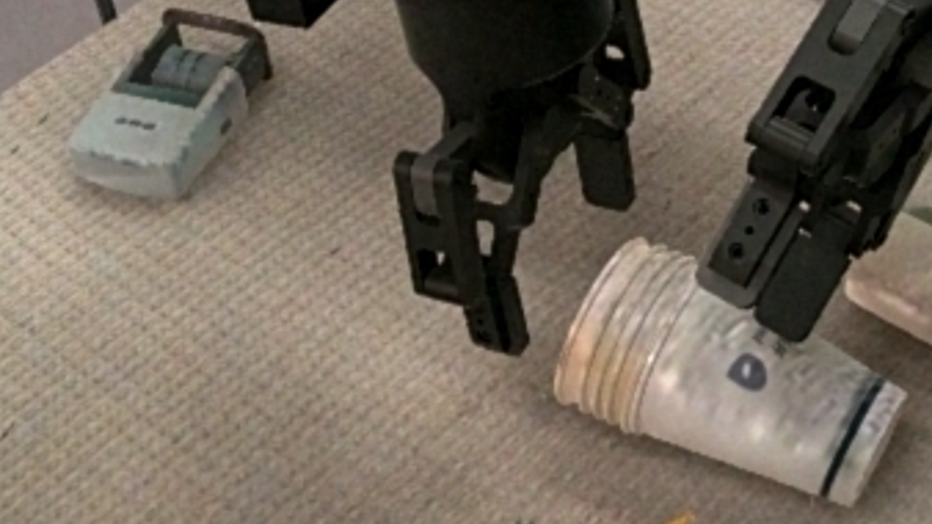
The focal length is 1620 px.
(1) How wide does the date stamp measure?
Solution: 0.067 metres
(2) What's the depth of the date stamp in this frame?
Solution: 0.798 metres
